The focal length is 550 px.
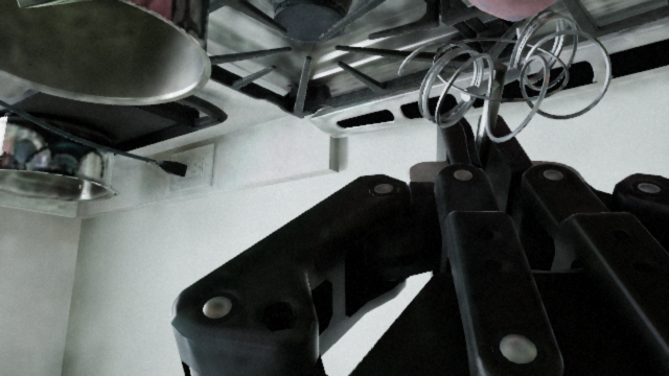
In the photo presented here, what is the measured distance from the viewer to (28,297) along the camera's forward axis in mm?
1154

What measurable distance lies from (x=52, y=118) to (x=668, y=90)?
81.6 centimetres

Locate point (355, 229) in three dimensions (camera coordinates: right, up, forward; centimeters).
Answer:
(0.4, -0.8, 11.0)

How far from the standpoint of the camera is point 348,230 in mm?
108

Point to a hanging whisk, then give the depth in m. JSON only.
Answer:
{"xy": [516, 71], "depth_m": 0.140}

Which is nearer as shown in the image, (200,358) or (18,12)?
(200,358)

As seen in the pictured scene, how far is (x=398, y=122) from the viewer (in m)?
0.71

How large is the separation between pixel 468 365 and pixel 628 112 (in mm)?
596

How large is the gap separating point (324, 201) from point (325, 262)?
17 millimetres

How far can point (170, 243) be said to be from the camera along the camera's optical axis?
3.406 feet

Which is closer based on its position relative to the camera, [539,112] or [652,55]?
[539,112]

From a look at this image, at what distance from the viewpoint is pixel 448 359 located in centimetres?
8.0

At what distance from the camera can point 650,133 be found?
0.57 metres

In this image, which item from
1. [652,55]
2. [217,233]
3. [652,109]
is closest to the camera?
[652,55]

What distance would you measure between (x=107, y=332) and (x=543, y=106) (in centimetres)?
92.3

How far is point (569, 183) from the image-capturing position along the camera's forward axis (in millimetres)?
120

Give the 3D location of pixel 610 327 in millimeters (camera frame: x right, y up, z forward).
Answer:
(43, -22, 85)

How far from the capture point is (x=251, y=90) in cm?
69.6
